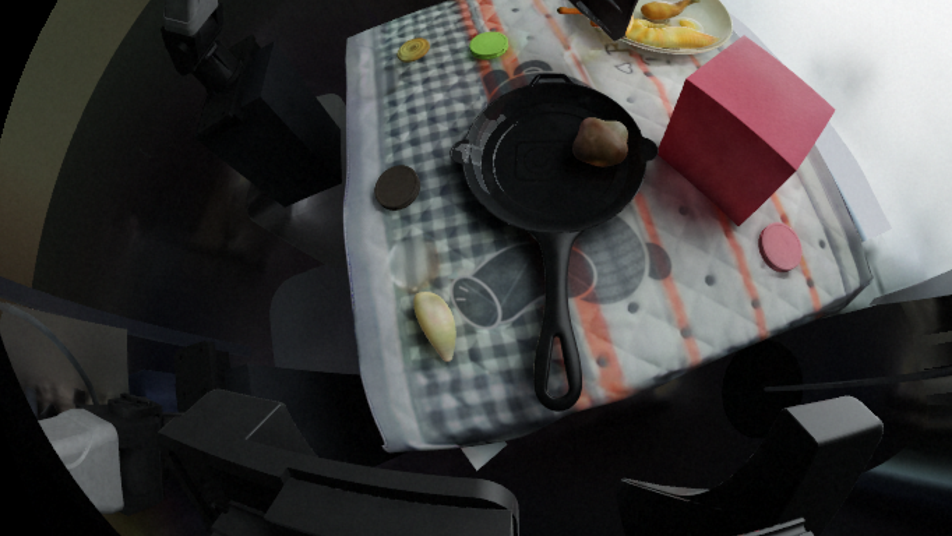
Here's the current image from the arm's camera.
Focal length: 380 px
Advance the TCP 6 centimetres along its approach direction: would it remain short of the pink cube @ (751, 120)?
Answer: yes
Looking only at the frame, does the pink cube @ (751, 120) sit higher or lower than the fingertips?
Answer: higher
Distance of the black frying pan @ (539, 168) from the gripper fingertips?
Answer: 25.4 centimetres
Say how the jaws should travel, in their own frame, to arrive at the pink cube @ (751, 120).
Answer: 15.0 centimetres to the right, then 16.7 centimetres up, then 12.8 centimetres forward
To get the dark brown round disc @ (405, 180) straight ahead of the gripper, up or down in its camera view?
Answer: up
